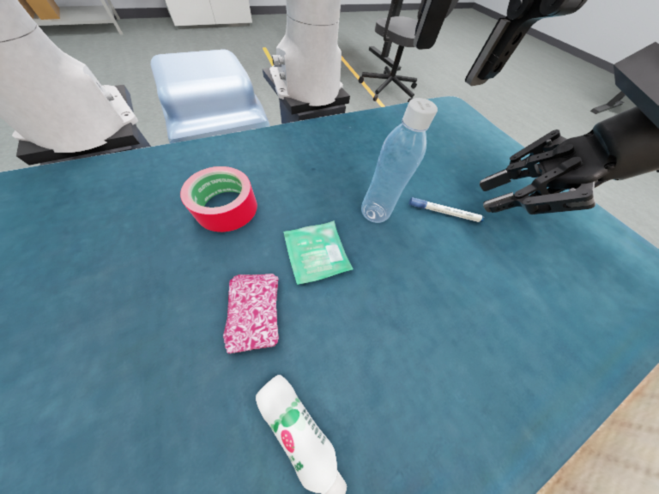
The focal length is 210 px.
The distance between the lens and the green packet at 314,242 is 332 millimeters.
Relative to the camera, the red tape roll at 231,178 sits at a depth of 347 millimeters.
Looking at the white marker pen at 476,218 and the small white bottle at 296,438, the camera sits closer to the small white bottle.
